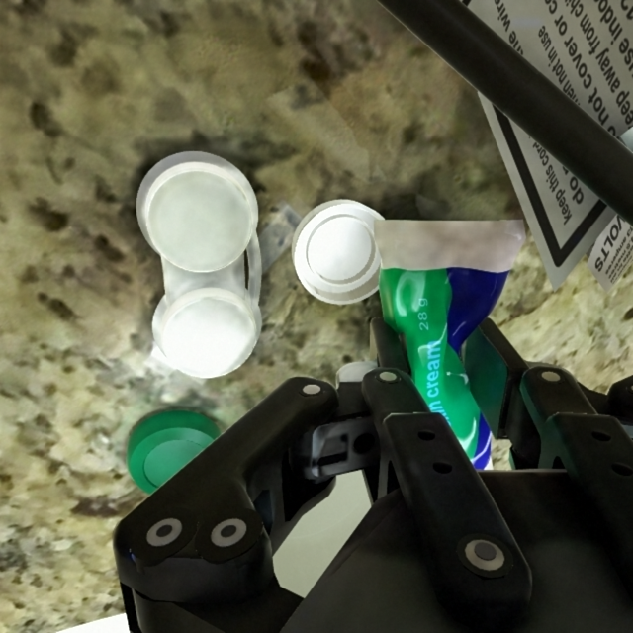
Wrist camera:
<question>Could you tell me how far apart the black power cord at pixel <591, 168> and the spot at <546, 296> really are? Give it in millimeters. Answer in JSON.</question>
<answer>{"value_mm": 115}</answer>
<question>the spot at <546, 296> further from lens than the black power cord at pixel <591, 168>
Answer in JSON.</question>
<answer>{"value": true}</answer>
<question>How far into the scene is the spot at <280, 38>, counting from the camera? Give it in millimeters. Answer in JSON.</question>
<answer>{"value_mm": 134}</answer>
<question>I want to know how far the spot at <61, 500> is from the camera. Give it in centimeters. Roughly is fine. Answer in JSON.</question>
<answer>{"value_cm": 18}</answer>
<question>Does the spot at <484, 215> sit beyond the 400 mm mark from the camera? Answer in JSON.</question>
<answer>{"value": false}</answer>
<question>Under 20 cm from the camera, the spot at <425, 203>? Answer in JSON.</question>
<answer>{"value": true}</answer>
